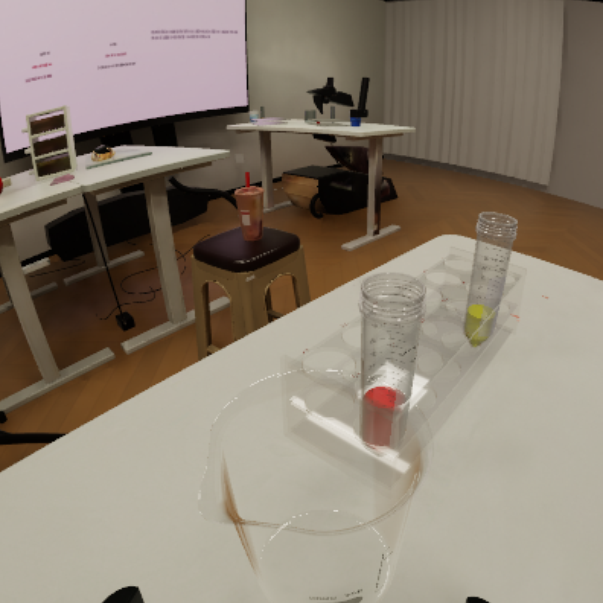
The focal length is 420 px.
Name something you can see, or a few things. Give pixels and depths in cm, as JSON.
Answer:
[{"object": "clear glass beaker", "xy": [311, 436], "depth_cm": 18.3}, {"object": "test tube", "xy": [390, 335], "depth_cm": 18.3}]

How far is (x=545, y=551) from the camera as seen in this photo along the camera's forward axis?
6.75 inches

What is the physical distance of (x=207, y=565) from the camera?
186mm

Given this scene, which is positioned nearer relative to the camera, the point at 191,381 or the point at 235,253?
the point at 191,381

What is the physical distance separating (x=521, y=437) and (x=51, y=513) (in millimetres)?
313

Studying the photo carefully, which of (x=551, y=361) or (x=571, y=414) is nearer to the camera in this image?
(x=571, y=414)

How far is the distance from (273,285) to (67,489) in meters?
1.807

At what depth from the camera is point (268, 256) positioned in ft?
4.046

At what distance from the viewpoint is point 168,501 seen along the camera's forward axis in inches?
8.77

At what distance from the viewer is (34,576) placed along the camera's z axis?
0.168 metres

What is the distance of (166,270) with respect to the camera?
1.575m

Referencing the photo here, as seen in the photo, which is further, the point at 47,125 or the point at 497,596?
the point at 47,125

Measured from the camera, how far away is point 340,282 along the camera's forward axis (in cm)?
202.3

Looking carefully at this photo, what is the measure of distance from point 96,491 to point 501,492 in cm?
25.0

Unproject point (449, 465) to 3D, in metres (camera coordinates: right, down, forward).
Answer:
(0.091, 0.102, 0.237)

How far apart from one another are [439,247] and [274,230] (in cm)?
90.4

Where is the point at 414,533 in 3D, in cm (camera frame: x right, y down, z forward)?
(5.9, 12.5, 19.7)

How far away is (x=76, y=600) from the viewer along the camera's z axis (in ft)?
0.525
